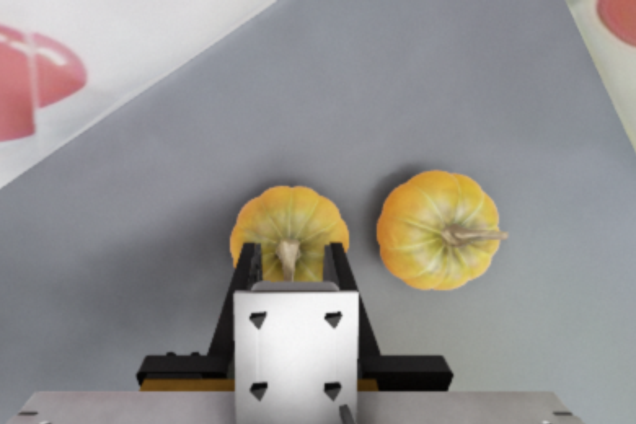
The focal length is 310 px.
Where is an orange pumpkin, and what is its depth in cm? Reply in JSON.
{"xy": [429, 220], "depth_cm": 19.0}
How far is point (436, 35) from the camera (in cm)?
22.5
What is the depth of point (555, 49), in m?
0.226
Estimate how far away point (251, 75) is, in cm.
22.8
